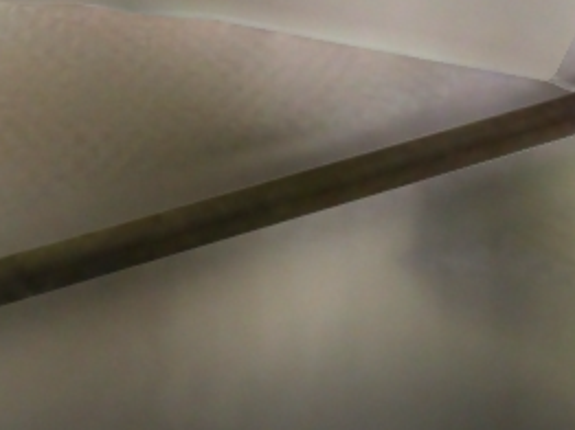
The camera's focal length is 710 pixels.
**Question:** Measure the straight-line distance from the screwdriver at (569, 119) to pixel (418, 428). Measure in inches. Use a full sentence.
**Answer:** Measured point to point, the screwdriver at (569, 119) and pixel (418, 428) are 1.8 in apart.

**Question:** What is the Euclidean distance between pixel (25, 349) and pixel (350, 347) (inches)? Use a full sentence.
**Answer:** Pixel (25, 349) and pixel (350, 347) sit about 1.5 in from each other.

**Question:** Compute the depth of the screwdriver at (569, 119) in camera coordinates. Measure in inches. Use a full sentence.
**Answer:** From the viewpoint of this photo, the screwdriver at (569, 119) is 3.7 in away.

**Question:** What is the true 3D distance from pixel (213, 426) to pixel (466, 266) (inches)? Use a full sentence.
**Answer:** The estimated distance from pixel (466, 266) to pixel (213, 426) is 1.5 in.

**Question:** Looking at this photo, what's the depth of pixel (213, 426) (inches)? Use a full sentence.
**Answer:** Pixel (213, 426) sits 3.1 in from the camera.

